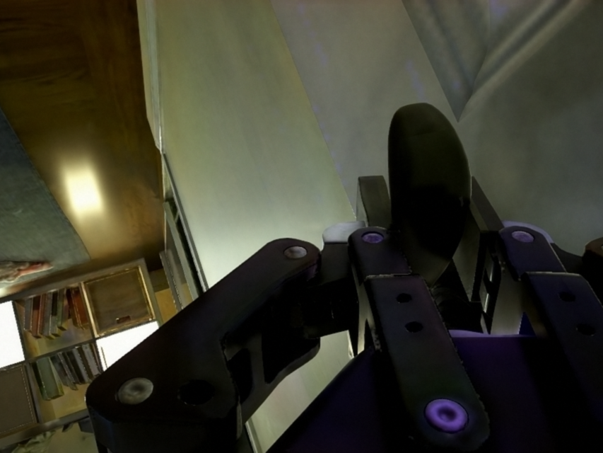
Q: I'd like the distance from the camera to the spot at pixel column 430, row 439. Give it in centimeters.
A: Approximately 6.9 centimeters.
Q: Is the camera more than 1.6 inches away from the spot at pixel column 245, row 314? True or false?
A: True
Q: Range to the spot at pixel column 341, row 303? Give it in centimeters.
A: Depth: 12.9 centimeters.
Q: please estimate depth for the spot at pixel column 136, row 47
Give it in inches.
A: 56.2 inches or so.
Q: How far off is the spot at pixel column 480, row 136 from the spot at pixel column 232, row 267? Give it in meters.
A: I get 0.972 meters.
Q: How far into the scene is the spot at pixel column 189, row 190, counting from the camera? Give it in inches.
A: Roughly 56.4 inches.
